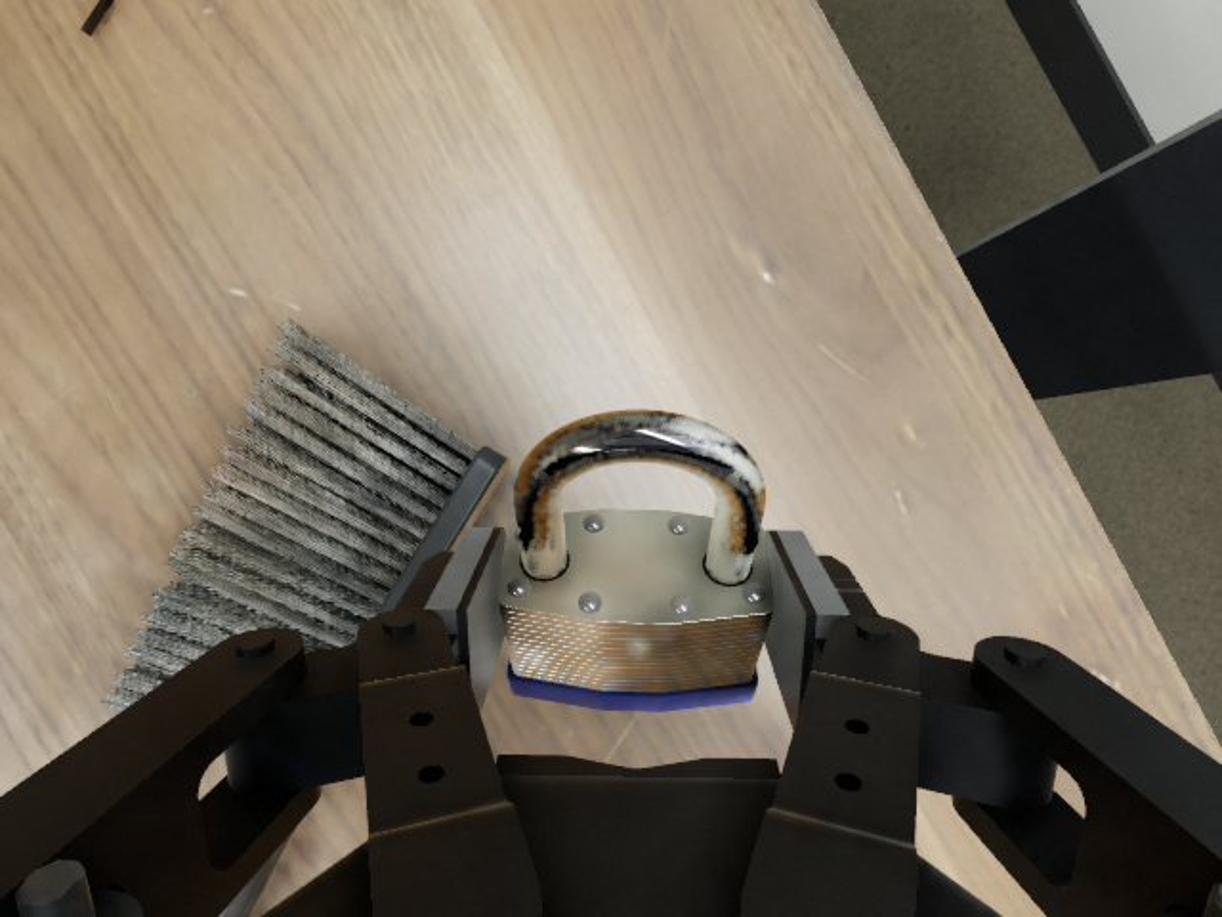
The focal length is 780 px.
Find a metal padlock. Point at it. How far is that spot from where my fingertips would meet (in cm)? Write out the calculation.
Where the fingertips would meet: pixel (633, 581), depth ≈ 15.2 cm
Metal padlock: pixel (610, 633), depth ≈ 13.9 cm
Ahead = object depth - fingertip depth = 13.9 - 15.2 = -1.3 cm
Right of the fingertips ≈ -0.5 cm
Down from the fingertips ≈ 0.7 cm
Distance = sqrt(ahead^2 + right^2 + down^2) = sqrt((-1.3)^2 + (-0.5)^2 + 0.7^2) = 1.6 cm
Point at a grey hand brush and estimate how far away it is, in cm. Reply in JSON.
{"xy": [346, 528], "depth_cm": 24.2}
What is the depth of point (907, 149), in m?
1.189
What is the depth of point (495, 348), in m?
0.265
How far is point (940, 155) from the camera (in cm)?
119.3
